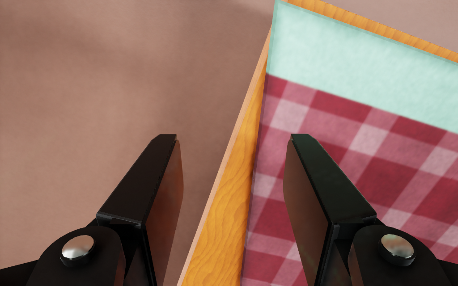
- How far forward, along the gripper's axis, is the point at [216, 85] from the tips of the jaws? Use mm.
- 143 mm
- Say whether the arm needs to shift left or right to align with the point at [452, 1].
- right
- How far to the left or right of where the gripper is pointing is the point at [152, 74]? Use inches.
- 2.5 in to the left
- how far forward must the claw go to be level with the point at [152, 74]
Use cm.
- 14.3 cm
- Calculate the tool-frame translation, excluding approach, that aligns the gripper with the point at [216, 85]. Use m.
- 0.011 m to the left, 0.015 m down
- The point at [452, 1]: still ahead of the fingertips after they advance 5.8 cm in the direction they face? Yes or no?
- yes
